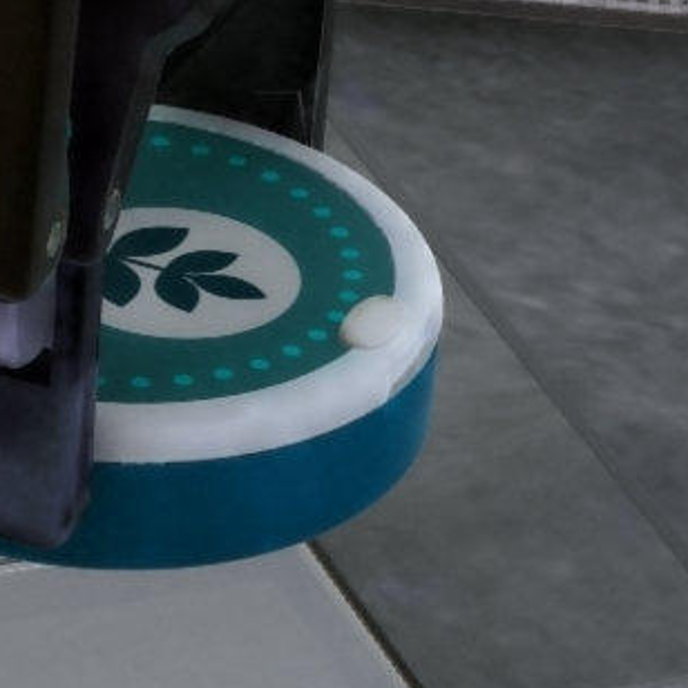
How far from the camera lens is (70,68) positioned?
2.370 feet

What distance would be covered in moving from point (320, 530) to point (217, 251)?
3.9 centimetres

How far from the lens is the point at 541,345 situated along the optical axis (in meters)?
0.96

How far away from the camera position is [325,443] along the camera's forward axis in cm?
78.5

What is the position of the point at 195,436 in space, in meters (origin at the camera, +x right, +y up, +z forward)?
(-0.017, -0.010, 0.776)

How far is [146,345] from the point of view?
79.0 cm

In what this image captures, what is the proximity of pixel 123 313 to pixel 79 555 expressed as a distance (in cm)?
3.1

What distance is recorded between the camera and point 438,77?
1018 mm

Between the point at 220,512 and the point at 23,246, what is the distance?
0.07 m

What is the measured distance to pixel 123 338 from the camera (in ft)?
2.60

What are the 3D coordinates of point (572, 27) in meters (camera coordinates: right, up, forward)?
(0.034, 0.047, 1.032)

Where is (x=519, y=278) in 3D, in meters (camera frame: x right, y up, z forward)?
(0.025, 0.009, 0.974)

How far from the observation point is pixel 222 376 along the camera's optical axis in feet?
2.58

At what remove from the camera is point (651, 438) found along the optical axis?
0.93 metres

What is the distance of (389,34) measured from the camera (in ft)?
3.37
